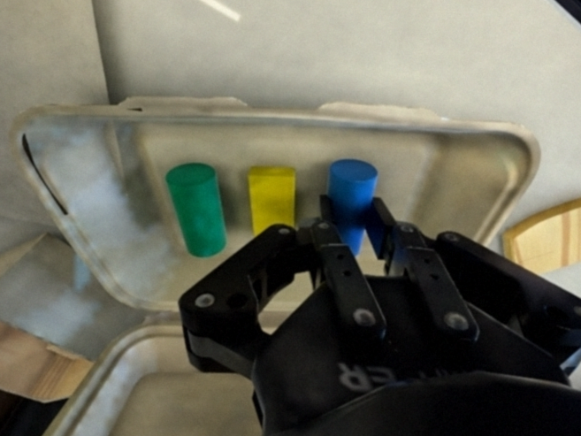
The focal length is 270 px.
Q1. Of the two, the green toy block near (204, 234) and the light wooden block near (554, 240), which is closest to the camera?
A1. the green toy block

Q2. Quick check: width of the green toy block near (204, 234)?
A2. ~1.0 in

Q3. Length of the green toy block near (204, 234) (longest side)?
A3. ~2.4 in

